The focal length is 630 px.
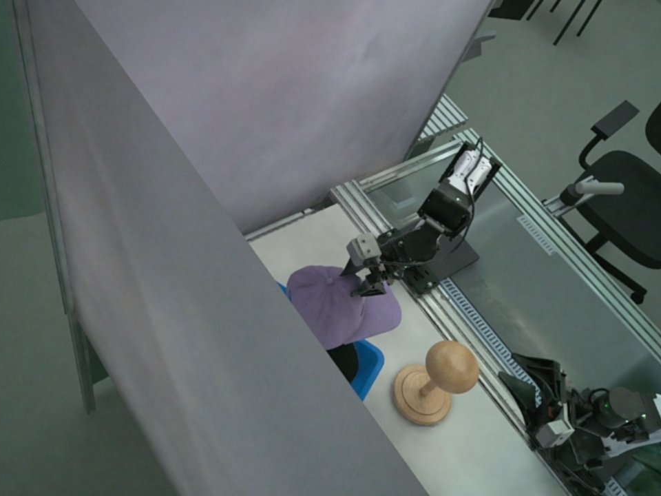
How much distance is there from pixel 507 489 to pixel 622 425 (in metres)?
0.387

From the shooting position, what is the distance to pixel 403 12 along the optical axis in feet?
4.280

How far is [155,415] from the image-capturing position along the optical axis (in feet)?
3.777

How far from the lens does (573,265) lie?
1.897 m

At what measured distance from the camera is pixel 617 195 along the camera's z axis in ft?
8.328

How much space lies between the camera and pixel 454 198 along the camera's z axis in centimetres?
113.7

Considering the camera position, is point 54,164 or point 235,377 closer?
point 235,377

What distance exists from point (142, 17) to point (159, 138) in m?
0.411

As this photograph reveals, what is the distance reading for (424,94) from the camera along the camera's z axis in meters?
1.673

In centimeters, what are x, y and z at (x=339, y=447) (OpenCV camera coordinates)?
(0.8, 17.1, 54.0)

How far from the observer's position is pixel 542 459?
152.1cm

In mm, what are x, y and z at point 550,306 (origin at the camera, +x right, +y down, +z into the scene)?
(612, 164, 1786)

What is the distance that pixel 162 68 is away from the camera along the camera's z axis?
3.324ft

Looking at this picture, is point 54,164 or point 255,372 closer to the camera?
point 255,372

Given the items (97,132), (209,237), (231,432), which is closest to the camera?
(209,237)

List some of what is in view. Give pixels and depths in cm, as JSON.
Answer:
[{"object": "wooden hat stand", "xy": [421, 386], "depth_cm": 151.5}]

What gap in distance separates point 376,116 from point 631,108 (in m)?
1.398

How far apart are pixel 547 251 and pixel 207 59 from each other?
1.240 metres
